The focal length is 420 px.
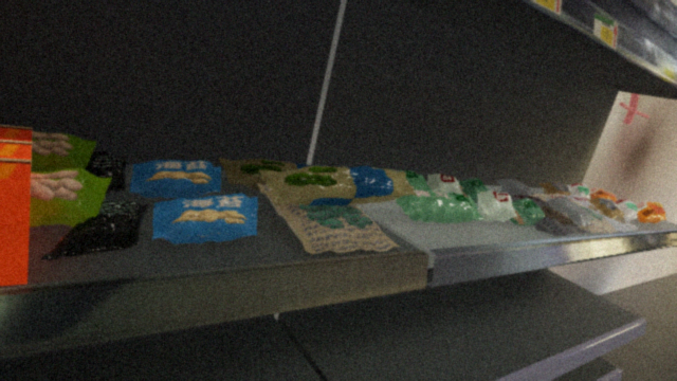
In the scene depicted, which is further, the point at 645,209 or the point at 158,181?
the point at 645,209

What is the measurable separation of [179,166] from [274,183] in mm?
133

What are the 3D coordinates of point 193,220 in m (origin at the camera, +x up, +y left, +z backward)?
(-0.030, 0.145, -0.415)

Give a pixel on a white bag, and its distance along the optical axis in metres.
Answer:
[489,207], 0.764 metres

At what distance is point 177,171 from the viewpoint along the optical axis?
0.53 metres

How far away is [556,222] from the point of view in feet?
2.73

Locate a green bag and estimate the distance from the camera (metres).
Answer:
(47, 199), 0.346 metres

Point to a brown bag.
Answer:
[287, 183]

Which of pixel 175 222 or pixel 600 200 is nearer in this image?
pixel 175 222

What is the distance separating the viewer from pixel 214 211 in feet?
1.43

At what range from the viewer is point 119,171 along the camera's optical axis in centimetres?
49.6

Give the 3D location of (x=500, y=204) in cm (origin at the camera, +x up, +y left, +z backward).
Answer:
(-2.6, -30.0, -76.8)

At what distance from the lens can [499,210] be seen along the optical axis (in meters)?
0.76

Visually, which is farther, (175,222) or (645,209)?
(645,209)

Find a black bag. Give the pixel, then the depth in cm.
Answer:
(111, 230), 38.0 cm

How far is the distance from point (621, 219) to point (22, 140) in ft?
3.92

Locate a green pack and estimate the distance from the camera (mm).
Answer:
(467, 207), 723 mm

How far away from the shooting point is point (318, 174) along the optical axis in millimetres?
534

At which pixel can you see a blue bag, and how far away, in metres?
[194, 221], 0.416 metres

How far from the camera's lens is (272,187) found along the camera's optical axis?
50.2 centimetres

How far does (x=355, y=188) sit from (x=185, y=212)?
223mm

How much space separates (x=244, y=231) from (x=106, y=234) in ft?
0.44

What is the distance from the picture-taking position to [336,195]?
53.7 centimetres
